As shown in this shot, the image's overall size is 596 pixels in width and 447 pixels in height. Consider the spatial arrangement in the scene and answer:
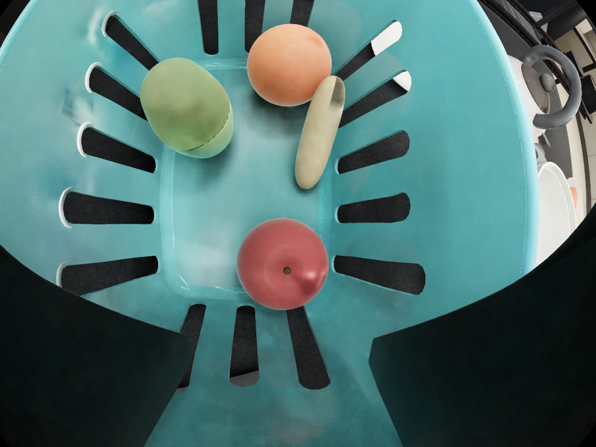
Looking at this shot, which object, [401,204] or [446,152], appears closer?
[446,152]

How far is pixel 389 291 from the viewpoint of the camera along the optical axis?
0.362ft

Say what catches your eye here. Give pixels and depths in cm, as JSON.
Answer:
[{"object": "lid", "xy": [537, 90], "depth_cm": 13.4}]

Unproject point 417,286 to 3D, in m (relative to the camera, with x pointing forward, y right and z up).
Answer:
(0.186, 0.099, -0.052)

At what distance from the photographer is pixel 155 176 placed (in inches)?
5.61

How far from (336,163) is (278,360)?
12.6cm

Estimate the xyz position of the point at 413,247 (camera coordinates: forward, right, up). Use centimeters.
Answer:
(10.1, 5.1, -1.1)

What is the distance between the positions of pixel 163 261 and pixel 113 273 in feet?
0.159

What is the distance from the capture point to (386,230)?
11.8 centimetres

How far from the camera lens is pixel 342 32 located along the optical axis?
12.8 centimetres

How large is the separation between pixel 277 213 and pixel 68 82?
0.474 ft

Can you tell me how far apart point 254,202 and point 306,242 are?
59 millimetres

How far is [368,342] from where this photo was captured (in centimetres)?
10.4

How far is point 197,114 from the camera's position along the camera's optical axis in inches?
4.05

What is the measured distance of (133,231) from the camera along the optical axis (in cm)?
12.0

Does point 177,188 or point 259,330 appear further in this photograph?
point 177,188

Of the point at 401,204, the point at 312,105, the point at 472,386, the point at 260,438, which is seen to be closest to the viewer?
the point at 472,386

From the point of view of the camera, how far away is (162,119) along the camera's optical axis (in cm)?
9.6
